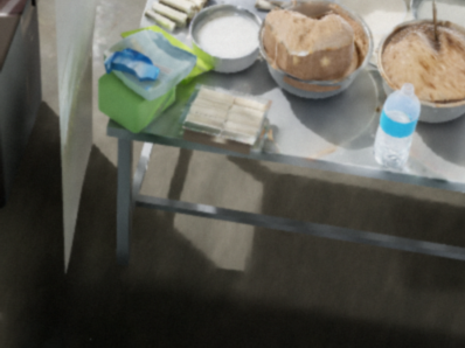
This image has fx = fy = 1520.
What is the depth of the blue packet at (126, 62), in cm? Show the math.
Physical span ≈ 13.4 cm
Endpoints: (106, 57), (159, 71)
Span in the image = sqrt((159 - 106)^2 + (71 - 57)^2) = 55 px
Distance = focal length * physical span / span in the image = 1520 * 13.4 / 55 = 370.3 cm
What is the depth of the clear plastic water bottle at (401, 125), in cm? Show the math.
Physical span ≈ 8.8 cm
Endpoints: (379, 120), (414, 129)
Span in the image = sqrt((414 - 379)^2 + (129 - 120)^2) = 36 px
Distance = focal length * physical span / span in the image = 1520 * 8.8 / 36 = 371.6 cm
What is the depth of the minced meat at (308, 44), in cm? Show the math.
Physical span ≈ 27.2 cm
Endpoints: (264, 44), (367, 46)
Span in the image = sqrt((367 - 264)^2 + (46 - 44)^2) = 103 px
Distance = focal length * physical span / span in the image = 1520 * 27.2 / 103 = 401.4 cm
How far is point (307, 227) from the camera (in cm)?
425.8
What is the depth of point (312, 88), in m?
3.881
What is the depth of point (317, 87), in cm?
387.6
